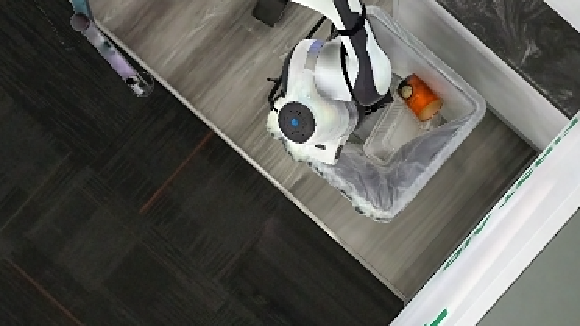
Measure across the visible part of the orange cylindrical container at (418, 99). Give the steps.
True span ~ 12.6 cm
Edges: (403, 78), (434, 115)
Apparent span = sqrt((434 - 403)**2 + (115 - 78)**2) = 48 px
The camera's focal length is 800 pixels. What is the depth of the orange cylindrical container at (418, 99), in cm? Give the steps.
Depth = focal length * true span / apparent span = 800 * 12.6 / 48 = 210.0 cm
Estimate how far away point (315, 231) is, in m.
2.509
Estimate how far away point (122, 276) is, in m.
2.505
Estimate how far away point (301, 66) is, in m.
1.325
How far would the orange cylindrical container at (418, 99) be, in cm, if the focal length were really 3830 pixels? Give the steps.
Depth = focal length * true span / apparent span = 3830 * 12.6 / 48 = 1005.4 cm
